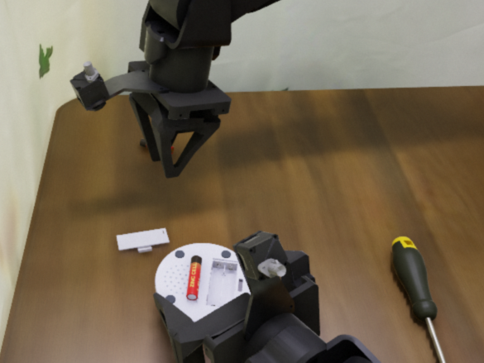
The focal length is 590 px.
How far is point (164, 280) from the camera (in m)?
0.529
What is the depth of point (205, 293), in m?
0.518
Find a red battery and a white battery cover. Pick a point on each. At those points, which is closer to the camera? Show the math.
Red battery: at (191, 286), depth ≈ 51.1 cm
White battery cover: at (131, 242), depth ≈ 61.8 cm
Comparison: 51.1 < 61.8
Answer: red battery
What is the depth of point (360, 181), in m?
0.690
